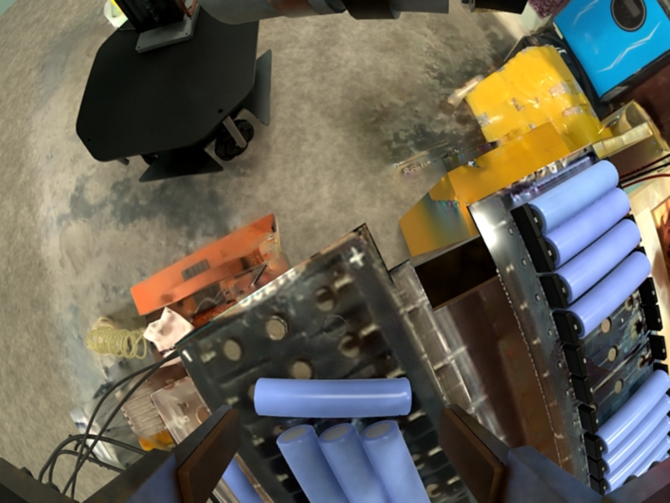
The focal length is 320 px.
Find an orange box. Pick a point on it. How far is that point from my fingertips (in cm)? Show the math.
Where the fingertips would meet: at (340, 431), depth ≈ 10.5 cm
Orange box: at (171, 283), depth ≈ 60.8 cm
Ahead = object depth - fingertip depth = 60.8 - 10.5 = 50.3 cm
Right of the fingertips ≈ -34.0 cm
Down from the fingertips ≈ 0.1 cm
Total distance = sqrt(ahead^2 + right^2 + down^2) = sqrt(50.3^2 + (-34.0)^2 + 0.1^2) = 60.7 cm
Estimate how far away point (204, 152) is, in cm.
81.1
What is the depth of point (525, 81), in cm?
63.2
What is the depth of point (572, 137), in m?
0.616
